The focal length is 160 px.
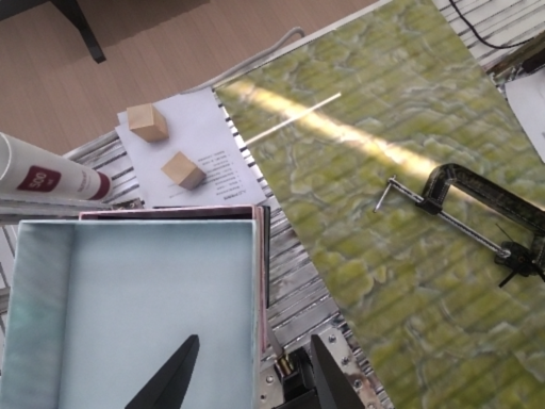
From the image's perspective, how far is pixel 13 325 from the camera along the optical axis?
10.0 cm

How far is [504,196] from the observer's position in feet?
1.147

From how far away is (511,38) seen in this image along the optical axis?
0.414m

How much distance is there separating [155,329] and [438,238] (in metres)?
0.503

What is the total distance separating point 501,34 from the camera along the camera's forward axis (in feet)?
1.362

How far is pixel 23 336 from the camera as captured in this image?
0.341ft

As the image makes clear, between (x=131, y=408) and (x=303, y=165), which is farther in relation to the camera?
(x=303, y=165)

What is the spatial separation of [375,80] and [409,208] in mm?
316

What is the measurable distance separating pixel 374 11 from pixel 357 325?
2.466ft

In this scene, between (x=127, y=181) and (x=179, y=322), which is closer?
(x=179, y=322)

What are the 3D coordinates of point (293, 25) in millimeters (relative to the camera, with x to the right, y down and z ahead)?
(164, -1416, 1276)

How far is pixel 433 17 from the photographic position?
1.366ft

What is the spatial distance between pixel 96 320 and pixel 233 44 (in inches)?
68.66

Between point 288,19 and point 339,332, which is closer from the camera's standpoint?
point 339,332

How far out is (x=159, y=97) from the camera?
118.5 cm

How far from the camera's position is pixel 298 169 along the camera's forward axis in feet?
1.190

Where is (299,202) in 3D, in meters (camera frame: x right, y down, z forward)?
(0.059, -0.004, 0.354)
